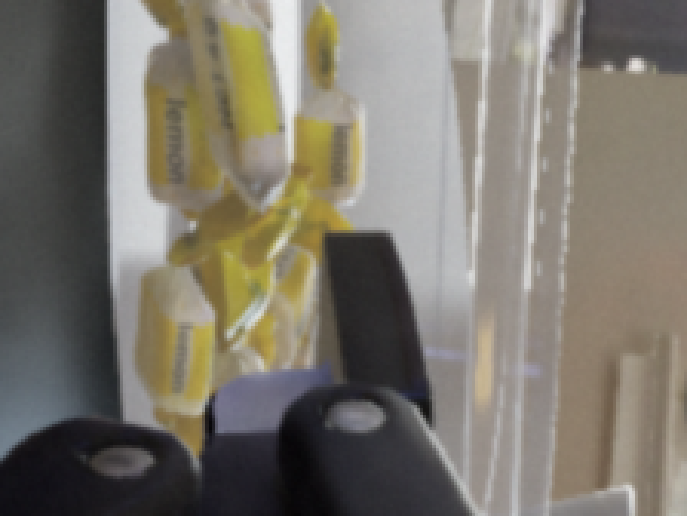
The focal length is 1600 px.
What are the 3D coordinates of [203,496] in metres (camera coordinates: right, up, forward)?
(-0.011, -0.018, 0.123)

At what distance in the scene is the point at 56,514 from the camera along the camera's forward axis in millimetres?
110

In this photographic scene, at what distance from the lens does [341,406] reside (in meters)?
0.125

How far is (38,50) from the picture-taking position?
0.190 m

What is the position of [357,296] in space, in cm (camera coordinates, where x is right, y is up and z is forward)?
(0.1, -0.4, 15.0)

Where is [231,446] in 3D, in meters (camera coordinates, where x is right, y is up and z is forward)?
(-0.009, -0.015, 0.130)

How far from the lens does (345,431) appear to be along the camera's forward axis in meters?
0.122

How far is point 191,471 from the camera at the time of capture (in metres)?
0.117

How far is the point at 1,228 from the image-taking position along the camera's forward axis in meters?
0.184

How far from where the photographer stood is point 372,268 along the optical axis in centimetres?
15.6

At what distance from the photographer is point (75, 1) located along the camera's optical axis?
201mm

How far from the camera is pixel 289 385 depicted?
14.0 cm
